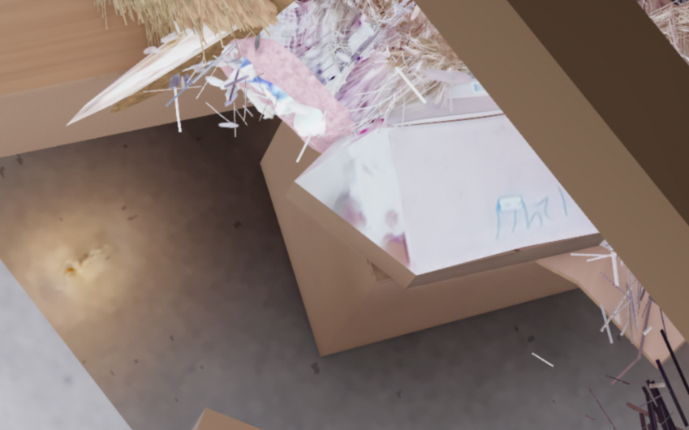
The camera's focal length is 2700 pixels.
Input: Estimate depth: the point at (498,266). Report lengths in cm.
Output: 430
Input: What distance is the point at (415,245) from the camera at? Report lengths in cm.
Output: 421
Input: The point at (336,331) — depth? Report lengths in cm.
Output: 461
Input: The point at (384,70) — depth? Report lengths in cm.
Output: 426
Input: How far away does the point at (537,271) sit from the point where this was shot? Report lengths in cm.
Output: 461
Input: What distance is there between the point at (336,331) and the point at (415,245)? Report lengths in cm.
Output: 44
Input: Where along the depth axis is the point at (389,265), counting from the camera? Report lengths in cm.
Output: 424
Input: Determine whether the point at (641,334) is located at a distance greater than 900 centimetres from the camera.
Output: No.
